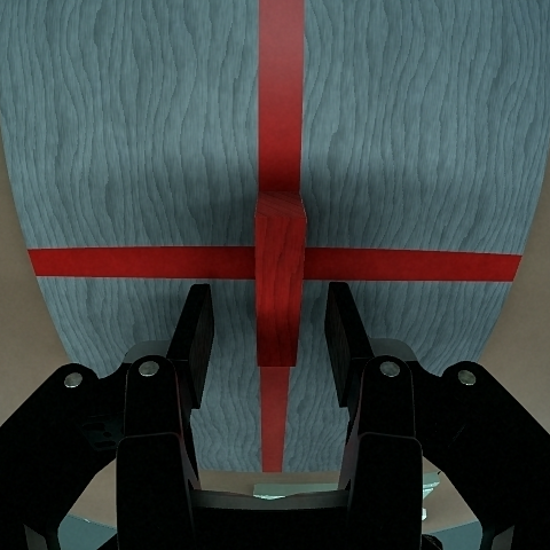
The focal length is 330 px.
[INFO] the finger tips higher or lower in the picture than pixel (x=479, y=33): lower
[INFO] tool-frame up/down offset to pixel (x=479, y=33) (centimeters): up 10.2
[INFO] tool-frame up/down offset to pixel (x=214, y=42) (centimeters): up 8.8
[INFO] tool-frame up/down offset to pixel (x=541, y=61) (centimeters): up 10.0
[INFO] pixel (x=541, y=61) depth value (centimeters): 7.8
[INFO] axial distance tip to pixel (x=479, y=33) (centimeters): 1.2
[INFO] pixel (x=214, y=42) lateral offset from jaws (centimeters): left 1.7
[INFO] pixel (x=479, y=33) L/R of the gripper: right
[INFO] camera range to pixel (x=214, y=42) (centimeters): 8.5
